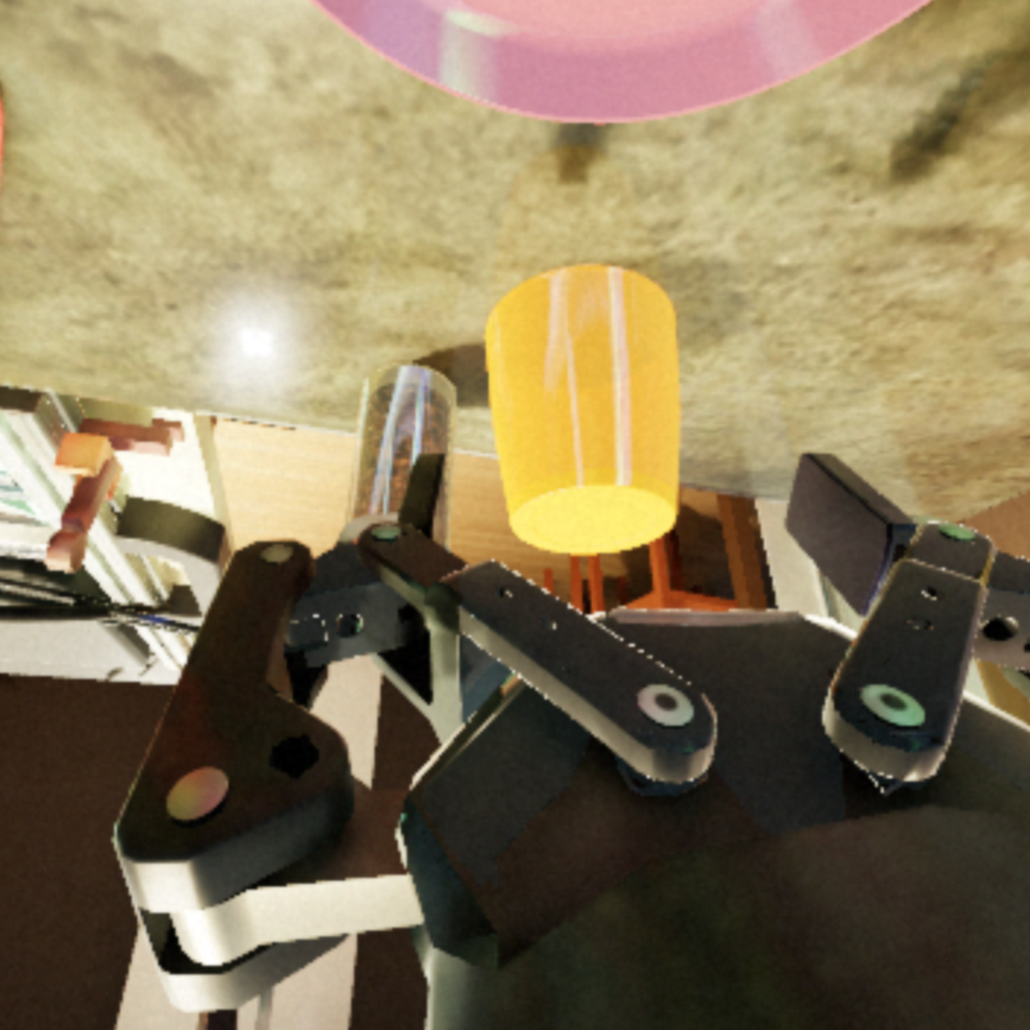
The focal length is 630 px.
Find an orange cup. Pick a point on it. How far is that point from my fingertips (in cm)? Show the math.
Where the fingertips would meet: at (609, 471), depth: about 17.0 cm
Orange cup: at (572, 323), depth: about 21.2 cm
Ahead = object depth - fingertip depth = 21.2 - 17.0 = 4.2 cm
Right of the fingertips: about -0.3 cm
Down from the fingertips: about -5.0 cm
Total distance = sqrt(ahead^2 + right^2 + down^2) = sqrt(4.2^2 + (-0.3)^2 + (-5.0)^2) = 6.5 cm
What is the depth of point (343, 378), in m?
0.28
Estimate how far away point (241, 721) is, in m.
0.07
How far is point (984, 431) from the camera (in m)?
0.31
